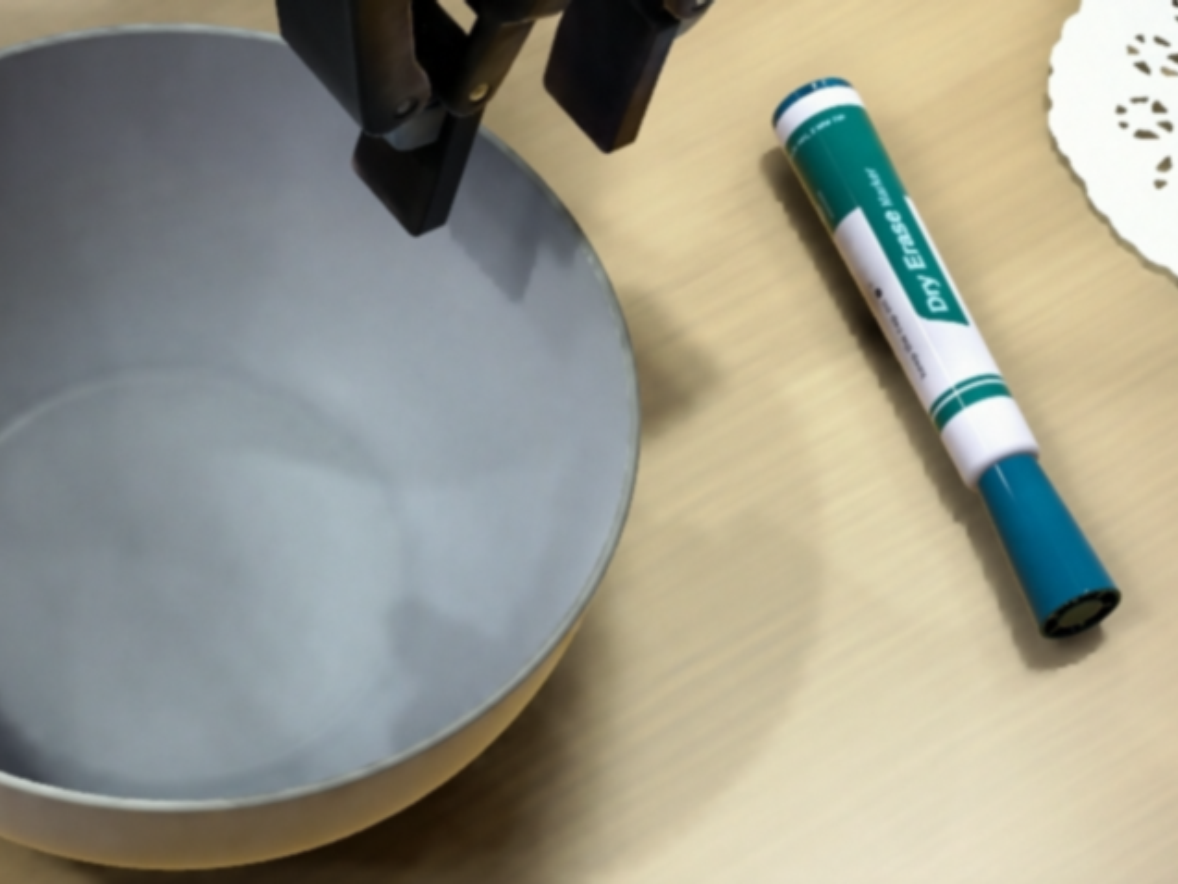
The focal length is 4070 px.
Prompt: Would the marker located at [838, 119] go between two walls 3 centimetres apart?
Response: Yes

